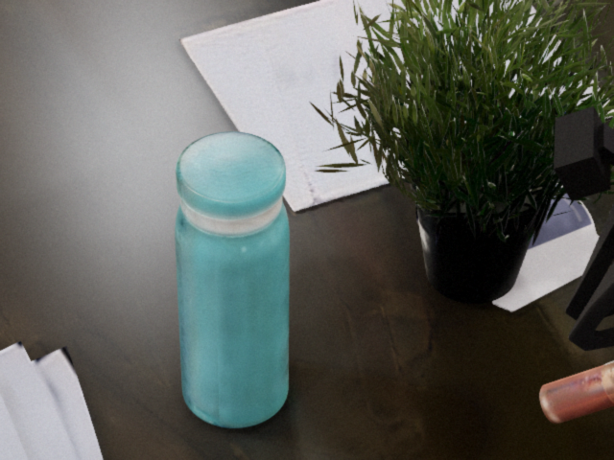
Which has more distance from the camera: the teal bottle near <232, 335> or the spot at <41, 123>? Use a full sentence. Checking the spot at <41, 123> against the teal bottle near <232, 335>, the farther from the camera turns out to be the spot at <41, 123>.
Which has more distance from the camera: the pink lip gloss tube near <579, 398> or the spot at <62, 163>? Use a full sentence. Checking the spot at <62, 163> against the pink lip gloss tube near <579, 398>, the farther from the camera turns out to be the spot at <62, 163>.
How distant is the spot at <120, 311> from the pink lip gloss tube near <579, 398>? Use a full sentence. The straight-line distance between the pink lip gloss tube near <579, 398> and the spot at <120, 311> is 0.34 m.
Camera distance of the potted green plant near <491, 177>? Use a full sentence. The potted green plant near <491, 177> has a depth from the camera of 1.20 m.
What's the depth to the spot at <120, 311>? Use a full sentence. The spot at <120, 311> lies at roughly 1.30 m from the camera.
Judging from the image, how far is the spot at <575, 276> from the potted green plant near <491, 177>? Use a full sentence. From the spot at <575, 276> to the potted green plant near <491, 177> it is 0.17 m.
